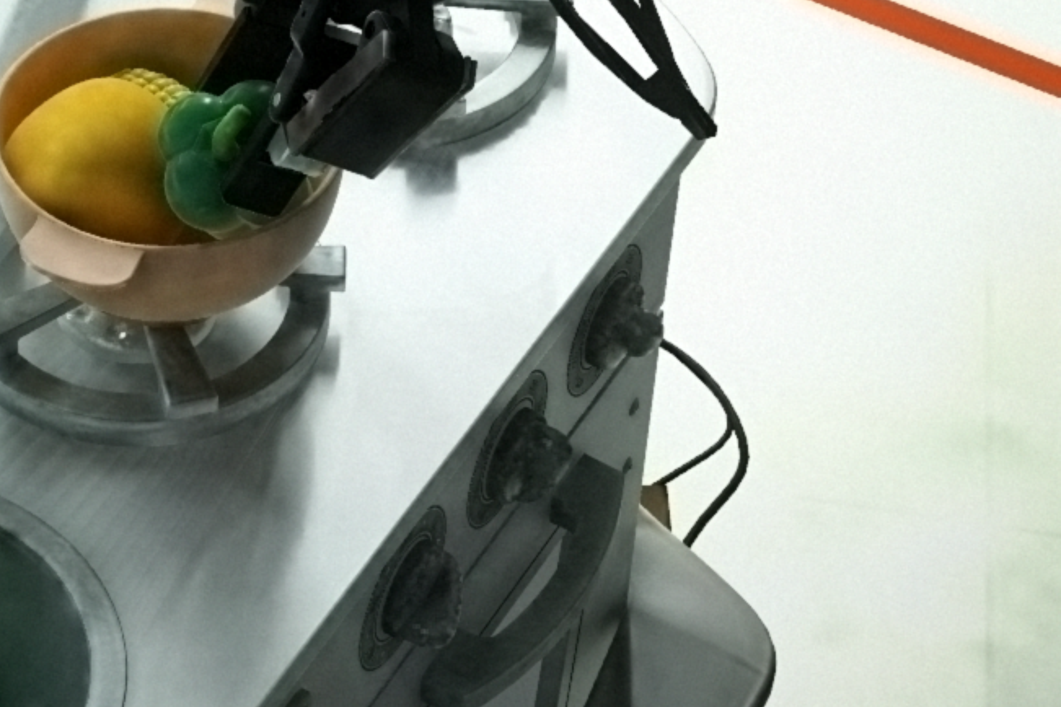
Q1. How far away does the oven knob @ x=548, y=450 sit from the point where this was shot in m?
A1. 1.23

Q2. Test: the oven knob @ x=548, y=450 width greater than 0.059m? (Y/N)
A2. N

